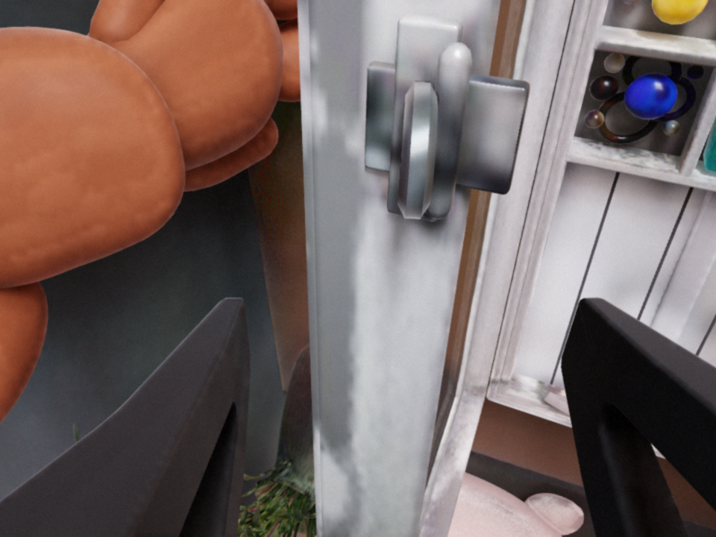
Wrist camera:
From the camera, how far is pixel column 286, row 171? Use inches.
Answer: 17.1 in
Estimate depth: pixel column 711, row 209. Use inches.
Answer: 11.2 in
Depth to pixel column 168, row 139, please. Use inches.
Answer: 8.3 in
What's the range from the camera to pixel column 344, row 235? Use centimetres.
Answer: 8.1 cm
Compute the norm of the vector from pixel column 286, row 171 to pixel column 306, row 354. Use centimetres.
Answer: 14.4 cm
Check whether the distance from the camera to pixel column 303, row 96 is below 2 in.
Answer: no
